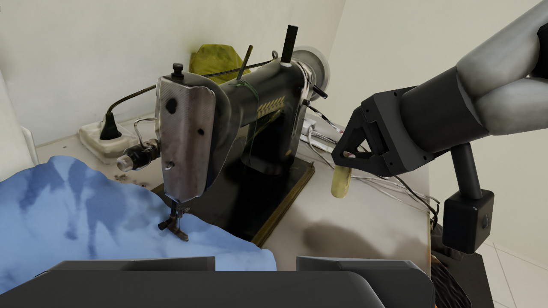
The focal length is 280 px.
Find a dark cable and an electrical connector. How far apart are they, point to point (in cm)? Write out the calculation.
Dark cable: pixel (432, 227), depth ≈ 51.0 cm
Electrical connector: pixel (109, 137), depth ≈ 44.6 cm
Difference across the image ≈ 58.1 cm
Depth difference = 51.0 − 44.6 = 6.4 cm
Straight-line distance = √(difference across the image² + depth difference²) = √(58.1² + 6.4²) = 58.5 cm
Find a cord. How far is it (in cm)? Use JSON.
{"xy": [124, 99], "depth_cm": 41.4}
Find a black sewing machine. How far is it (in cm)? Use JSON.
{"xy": [265, 182], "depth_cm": 47.2}
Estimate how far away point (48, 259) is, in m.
0.26
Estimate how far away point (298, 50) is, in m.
0.52
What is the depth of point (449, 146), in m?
0.22
